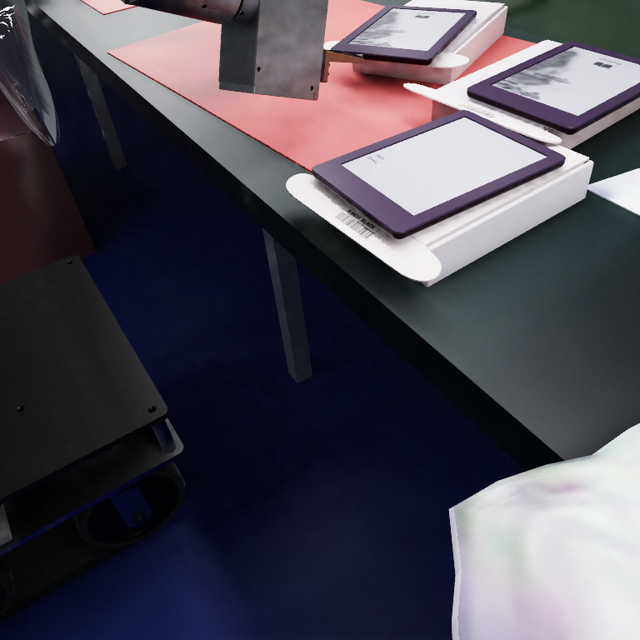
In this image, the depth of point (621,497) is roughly 26.7 centimeters.
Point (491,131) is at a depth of 48.4 centimeters.
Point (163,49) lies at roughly 82.6 centimeters from the camera.
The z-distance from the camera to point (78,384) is 87.4 centimeters.
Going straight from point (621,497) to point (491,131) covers 31.8 centimeters.
